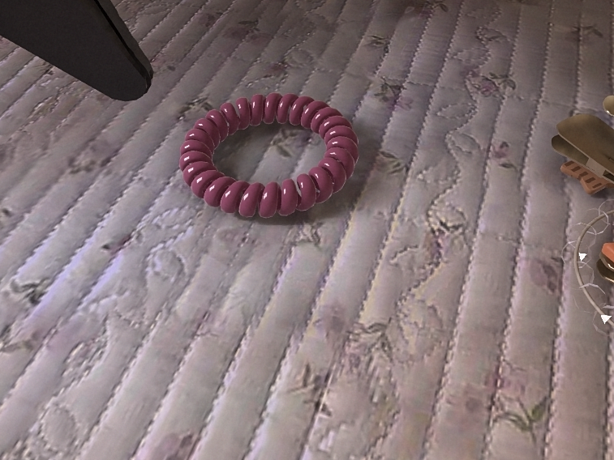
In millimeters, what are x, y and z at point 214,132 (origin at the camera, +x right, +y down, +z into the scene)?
(-29, -31, 183)

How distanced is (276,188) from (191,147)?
1.29 inches

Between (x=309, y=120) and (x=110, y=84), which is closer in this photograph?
(x=110, y=84)

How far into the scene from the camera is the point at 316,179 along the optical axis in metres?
0.165

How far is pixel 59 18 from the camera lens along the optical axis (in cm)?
8.9

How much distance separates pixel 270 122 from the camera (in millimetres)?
194

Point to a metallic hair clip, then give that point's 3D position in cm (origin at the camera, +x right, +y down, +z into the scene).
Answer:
(588,159), at (8.1, -2.0, 16.7)

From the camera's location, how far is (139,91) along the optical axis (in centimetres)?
10.2

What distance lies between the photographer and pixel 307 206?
165 millimetres

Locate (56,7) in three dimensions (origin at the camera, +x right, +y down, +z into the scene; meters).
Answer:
(-0.038, -0.033, 0.087)

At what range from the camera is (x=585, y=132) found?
0.544ft

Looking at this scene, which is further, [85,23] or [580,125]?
[580,125]

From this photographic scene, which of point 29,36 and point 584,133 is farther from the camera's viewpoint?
point 584,133

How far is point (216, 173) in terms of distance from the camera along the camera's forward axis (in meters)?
0.168

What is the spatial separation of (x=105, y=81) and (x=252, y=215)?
7.1cm

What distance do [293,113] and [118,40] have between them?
9.8 cm

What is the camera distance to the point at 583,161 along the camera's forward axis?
0.166 m

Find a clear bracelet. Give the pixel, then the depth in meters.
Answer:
(609,317), 0.133 meters

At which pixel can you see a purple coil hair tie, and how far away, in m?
(212, 192), 0.164 m
